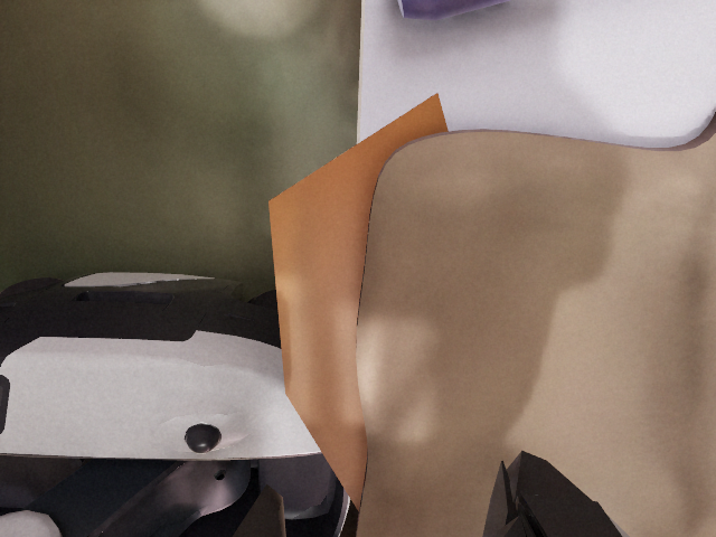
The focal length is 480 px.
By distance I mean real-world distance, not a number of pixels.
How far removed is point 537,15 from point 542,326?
2.48 inches

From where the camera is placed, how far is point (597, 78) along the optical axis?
8.9 cm

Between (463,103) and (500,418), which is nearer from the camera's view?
(463,103)

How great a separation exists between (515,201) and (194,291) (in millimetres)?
767

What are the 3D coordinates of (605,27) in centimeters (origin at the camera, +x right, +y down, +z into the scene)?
(4.4, -4.3, 8.5)

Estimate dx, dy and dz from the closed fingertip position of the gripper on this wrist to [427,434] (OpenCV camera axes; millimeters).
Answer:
(14, -10, 17)

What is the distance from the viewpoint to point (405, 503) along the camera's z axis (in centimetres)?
13.2

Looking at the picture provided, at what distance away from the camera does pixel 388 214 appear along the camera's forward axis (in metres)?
0.096

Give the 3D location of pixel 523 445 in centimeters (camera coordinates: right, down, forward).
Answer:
(4.2, 4.6, 12.2)

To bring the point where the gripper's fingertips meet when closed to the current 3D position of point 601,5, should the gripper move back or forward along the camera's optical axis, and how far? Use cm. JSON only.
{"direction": "back", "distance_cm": 2.0}

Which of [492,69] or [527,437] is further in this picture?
[527,437]

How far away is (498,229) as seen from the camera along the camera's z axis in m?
0.097

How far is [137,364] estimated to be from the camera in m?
0.645

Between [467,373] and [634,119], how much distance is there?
0.209ft

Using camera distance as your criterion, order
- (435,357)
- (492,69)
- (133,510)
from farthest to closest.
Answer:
(133,510), (435,357), (492,69)

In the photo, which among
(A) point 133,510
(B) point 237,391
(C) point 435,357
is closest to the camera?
(C) point 435,357

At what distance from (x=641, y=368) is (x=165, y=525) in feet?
2.933

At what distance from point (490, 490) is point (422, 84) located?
105mm

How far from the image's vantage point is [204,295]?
2.573 ft

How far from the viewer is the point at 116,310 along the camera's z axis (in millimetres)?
718

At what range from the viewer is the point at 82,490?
2.304 ft

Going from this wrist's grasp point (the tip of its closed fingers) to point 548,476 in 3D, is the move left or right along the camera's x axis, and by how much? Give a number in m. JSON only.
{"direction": "right", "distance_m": 0.027}

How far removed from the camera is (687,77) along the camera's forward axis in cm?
8.9

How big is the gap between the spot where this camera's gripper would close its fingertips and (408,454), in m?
0.023

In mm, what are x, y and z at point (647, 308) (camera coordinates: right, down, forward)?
(64, 9, 105)

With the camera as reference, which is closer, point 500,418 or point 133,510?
point 500,418

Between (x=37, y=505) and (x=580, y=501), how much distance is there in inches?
32.89
